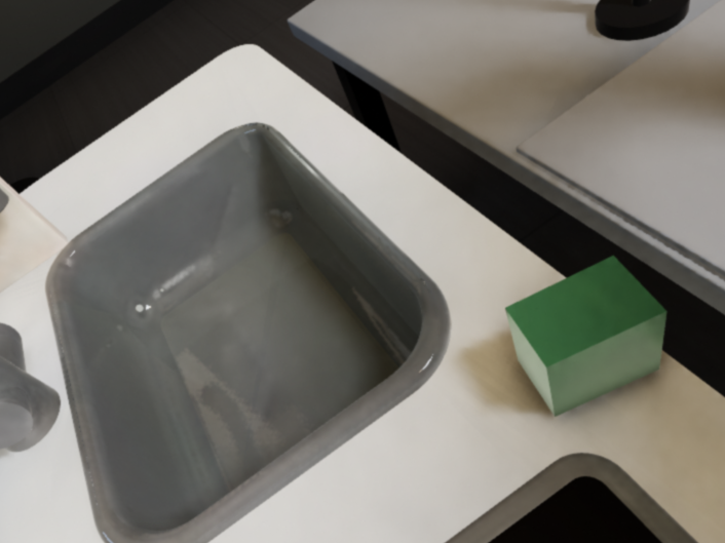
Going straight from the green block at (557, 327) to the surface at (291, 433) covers 171 millimetres.
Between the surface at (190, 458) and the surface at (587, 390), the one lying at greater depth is the surface at (190, 458).
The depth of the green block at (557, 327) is 185 millimetres.
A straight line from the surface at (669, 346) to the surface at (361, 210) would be 635 millimetres long.
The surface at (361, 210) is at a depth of 301 millimetres.
